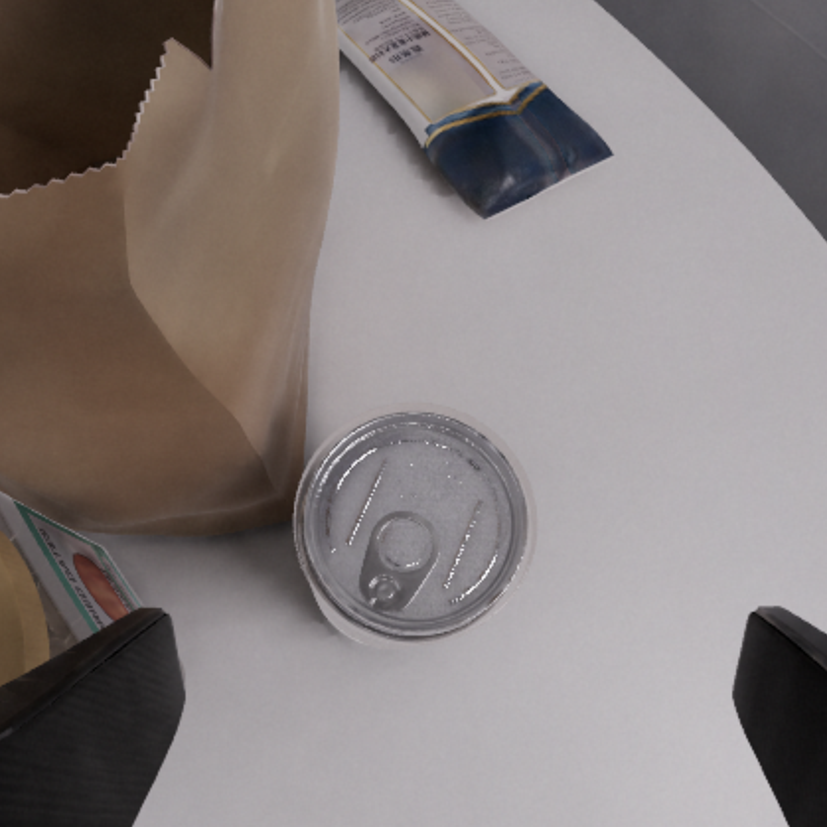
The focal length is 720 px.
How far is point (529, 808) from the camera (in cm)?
31.3
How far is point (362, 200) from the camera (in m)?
0.364
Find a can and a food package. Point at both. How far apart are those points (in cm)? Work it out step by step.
Can: at (433, 547), depth ≈ 20.8 cm
Food package: at (405, 14), depth ≈ 36.7 cm
Offset in the image plane ≈ 31.8 cm
Depth offset = 36.7 − 20.8 = 15.9 cm
Straight-line distance = √(offset in the image plane² + depth offset²) = √(31.8² + 15.9²) = 35.6 cm
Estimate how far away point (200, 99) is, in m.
0.082
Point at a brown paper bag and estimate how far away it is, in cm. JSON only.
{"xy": [139, 38], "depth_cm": 25.9}
